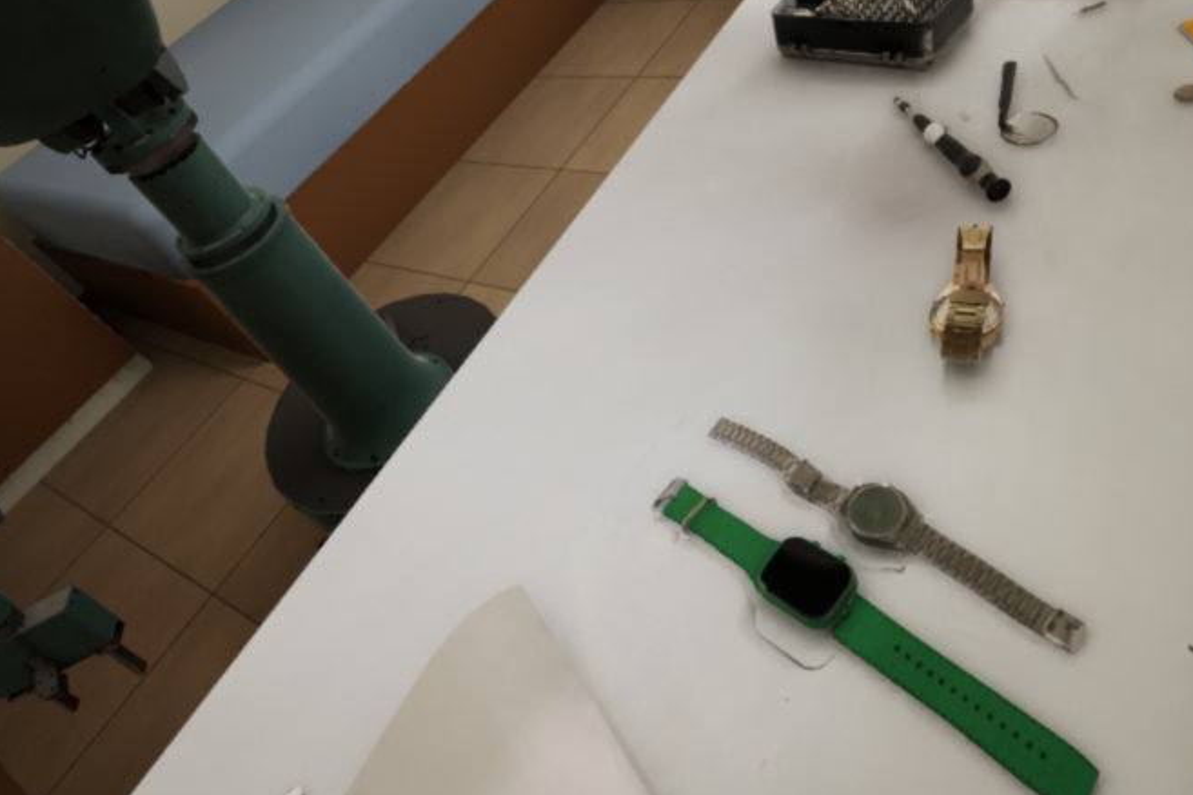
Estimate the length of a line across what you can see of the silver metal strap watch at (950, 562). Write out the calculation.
True size: about 22.0 cm
Edge pixels: (735, 419), (1075, 646)
Size in pixels = sqrt((1075 - 735)^2 + (646 - 419)^2) = 409 px
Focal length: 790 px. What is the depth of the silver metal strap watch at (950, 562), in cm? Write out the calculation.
Distance from the camera = focal length * true size / size in pixels = 790 * 22.0 / 409 = 42.5 cm
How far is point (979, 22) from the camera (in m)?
0.72
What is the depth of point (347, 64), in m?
2.06
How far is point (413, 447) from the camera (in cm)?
59.2
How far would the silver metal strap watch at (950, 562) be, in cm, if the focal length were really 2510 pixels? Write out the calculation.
Distance from the camera = focal length * true size / size in pixels = 2510 * 22.0 / 409 = 135.0 cm
